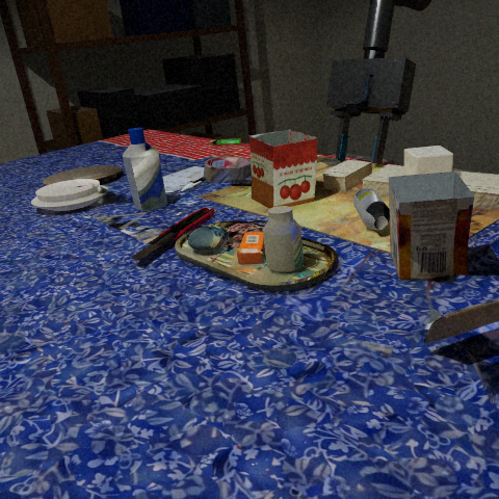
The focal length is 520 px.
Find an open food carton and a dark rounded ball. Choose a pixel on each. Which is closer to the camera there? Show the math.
Open food carton: at (420, 220), depth ≈ 53.7 cm
Dark rounded ball: at (214, 238), depth ≈ 66.9 cm
Comparison: 53.7 < 66.9
Closer: open food carton
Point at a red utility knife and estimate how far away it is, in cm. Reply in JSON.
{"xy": [206, 213], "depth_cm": 82.1}
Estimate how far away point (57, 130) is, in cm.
237.6
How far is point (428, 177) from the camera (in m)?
0.582
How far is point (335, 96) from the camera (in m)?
0.945
